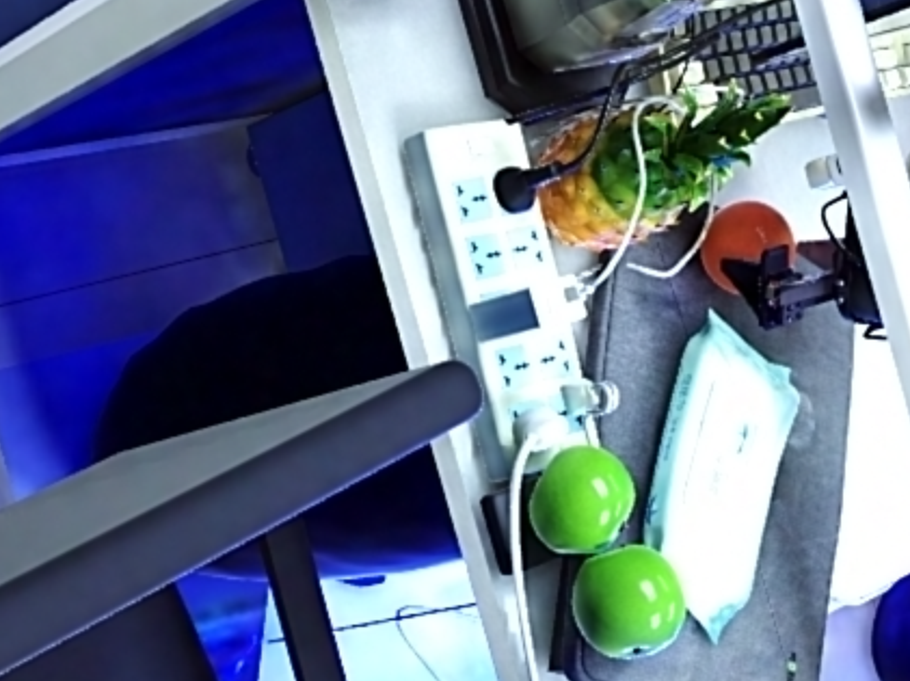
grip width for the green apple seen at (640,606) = 0.08 m.
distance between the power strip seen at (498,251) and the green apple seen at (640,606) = 0.28 m.
